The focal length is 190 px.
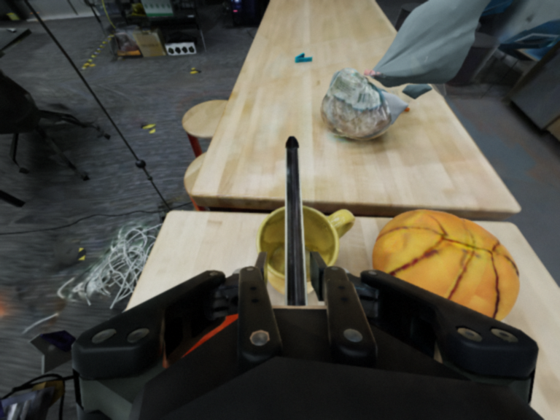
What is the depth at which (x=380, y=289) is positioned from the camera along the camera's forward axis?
0.093 metres

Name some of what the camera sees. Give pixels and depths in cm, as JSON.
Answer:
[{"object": "long flat bar", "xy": [296, 292], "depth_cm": 13.8}]

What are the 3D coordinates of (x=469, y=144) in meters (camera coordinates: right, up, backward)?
(0.418, 0.145, -0.426)

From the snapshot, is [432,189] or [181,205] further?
[181,205]

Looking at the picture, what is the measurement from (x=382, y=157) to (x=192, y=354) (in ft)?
1.487

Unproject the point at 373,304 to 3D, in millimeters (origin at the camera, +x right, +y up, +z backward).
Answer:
(47, -47, -97)

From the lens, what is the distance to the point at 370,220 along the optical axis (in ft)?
1.081

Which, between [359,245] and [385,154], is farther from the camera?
[385,154]

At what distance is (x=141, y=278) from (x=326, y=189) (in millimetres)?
331

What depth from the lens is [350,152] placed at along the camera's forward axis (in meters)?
0.418

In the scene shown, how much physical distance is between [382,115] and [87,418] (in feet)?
1.526

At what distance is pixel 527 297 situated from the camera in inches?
10.29

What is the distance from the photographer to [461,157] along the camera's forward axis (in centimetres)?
40.3

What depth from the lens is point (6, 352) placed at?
1.012 m

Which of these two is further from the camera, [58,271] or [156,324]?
[58,271]

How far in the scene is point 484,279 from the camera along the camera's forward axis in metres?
0.172

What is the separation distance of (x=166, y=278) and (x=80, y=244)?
1600 millimetres

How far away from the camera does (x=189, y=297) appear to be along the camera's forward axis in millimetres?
83
